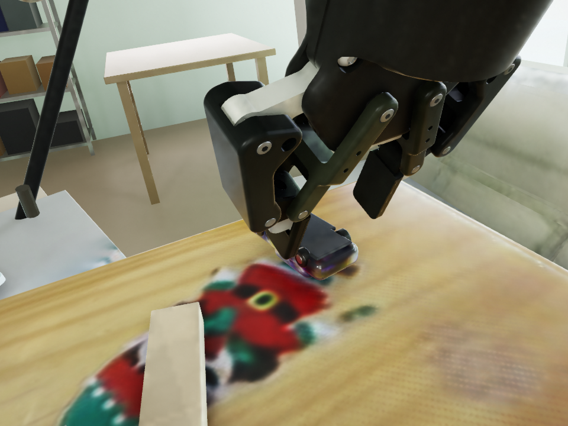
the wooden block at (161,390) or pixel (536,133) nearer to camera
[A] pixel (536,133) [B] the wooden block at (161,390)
[B] the wooden block at (161,390)
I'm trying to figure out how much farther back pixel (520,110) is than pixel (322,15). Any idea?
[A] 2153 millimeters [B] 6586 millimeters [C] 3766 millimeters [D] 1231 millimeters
[D] 1231 millimeters
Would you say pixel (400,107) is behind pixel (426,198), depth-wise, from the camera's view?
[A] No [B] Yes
[A] No
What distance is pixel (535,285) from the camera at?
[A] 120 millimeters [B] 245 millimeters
[B] 245 millimeters
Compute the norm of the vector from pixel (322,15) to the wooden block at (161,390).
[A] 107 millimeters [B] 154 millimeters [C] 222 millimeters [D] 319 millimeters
[B] 154 millimeters
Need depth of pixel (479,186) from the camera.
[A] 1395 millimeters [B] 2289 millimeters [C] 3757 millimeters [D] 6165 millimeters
[A] 1395 millimeters
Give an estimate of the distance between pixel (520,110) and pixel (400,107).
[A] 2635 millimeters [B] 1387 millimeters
[B] 1387 millimeters
